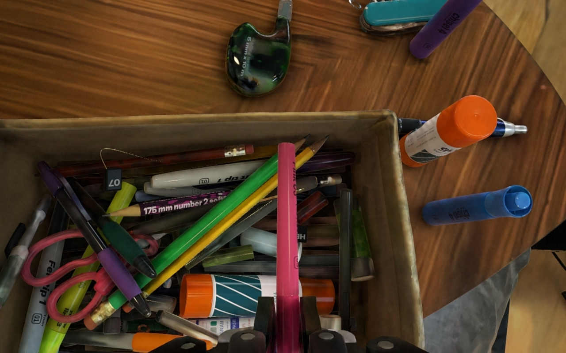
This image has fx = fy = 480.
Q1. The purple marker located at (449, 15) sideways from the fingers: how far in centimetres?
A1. right 11.2

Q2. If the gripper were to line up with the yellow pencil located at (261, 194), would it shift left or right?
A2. left

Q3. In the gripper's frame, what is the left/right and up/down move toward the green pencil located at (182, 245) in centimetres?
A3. left 6.3, then up 0.8

